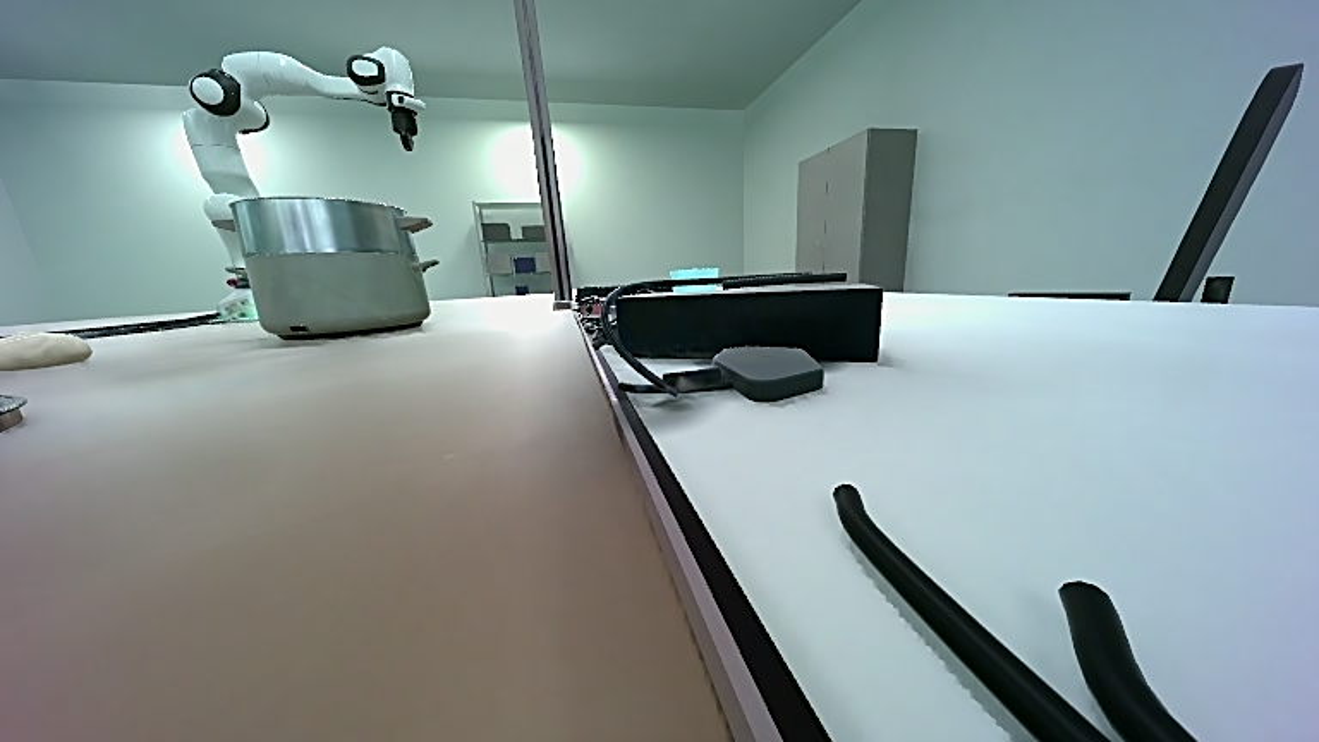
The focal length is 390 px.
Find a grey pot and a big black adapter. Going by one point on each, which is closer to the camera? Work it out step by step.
Grey pot: at (354, 296), depth ≈ 62.3 cm
Big black adapter: at (765, 323), depth ≈ 30.3 cm
Comparison: 30.3 < 62.3
Closer: big black adapter
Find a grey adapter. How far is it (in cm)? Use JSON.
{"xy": [751, 366], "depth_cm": 24.2}
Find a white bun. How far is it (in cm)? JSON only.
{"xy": [62, 354], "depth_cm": 51.4}
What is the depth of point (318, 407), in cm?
26.0
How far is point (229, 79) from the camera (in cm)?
114.2
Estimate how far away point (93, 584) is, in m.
0.11
